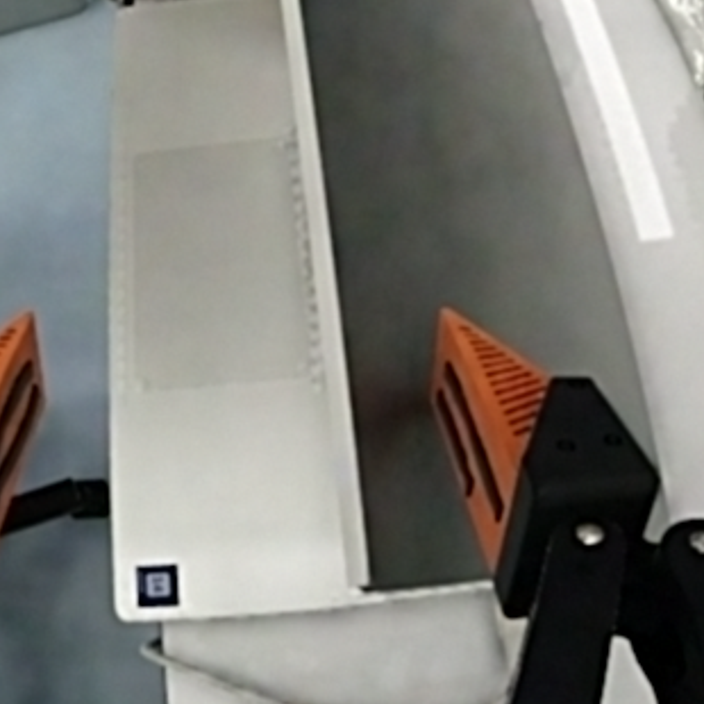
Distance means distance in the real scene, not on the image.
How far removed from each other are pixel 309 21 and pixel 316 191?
2.15 inches

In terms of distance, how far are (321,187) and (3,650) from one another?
1.084 meters

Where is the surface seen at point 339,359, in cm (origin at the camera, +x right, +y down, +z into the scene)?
(-0.3, 0.2, 18.2)

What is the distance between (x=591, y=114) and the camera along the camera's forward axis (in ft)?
1.385

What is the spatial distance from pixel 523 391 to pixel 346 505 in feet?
0.139

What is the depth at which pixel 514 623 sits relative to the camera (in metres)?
0.331

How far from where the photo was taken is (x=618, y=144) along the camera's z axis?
417 millimetres

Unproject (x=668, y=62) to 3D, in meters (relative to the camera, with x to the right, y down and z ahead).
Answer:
(0.181, -0.154, 0.434)

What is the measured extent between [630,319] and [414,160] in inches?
7.49

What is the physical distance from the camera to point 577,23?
44.1cm

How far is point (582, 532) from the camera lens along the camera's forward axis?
131 millimetres

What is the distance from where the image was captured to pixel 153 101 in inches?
16.02

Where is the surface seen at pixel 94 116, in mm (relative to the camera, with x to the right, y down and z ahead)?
(-429, -386, 1326)

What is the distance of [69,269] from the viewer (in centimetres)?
123.9

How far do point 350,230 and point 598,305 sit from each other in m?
0.177

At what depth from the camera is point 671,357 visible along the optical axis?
0.381 metres

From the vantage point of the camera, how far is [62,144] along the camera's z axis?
130.9cm

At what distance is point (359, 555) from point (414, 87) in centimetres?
15.3
